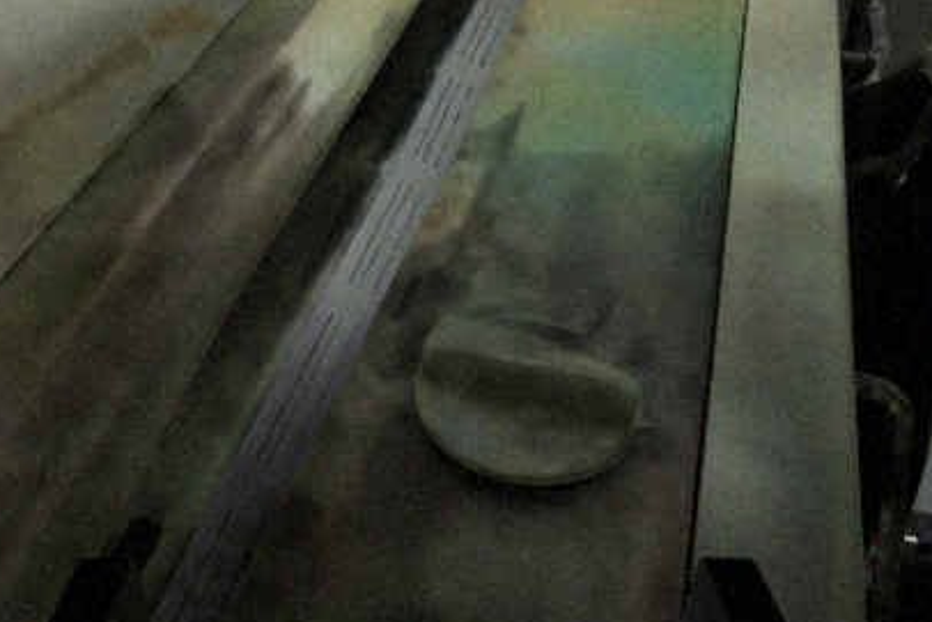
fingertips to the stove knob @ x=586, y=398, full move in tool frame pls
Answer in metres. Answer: right 0.039 metres, down 0.014 metres and forward 0.051 metres
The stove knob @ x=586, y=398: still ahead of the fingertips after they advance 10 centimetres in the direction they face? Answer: no
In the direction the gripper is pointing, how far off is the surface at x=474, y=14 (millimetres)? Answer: 260 millimetres
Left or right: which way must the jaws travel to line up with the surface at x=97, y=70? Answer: left
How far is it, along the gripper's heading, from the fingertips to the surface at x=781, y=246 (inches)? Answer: 4.5 inches
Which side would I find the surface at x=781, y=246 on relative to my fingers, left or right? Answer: right
